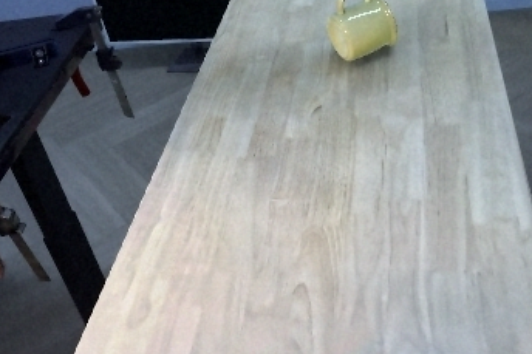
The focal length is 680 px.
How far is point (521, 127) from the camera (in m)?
2.03
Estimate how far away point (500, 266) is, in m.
0.74
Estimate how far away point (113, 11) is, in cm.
269.1
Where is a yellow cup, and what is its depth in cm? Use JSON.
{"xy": [370, 28], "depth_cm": 111.8}
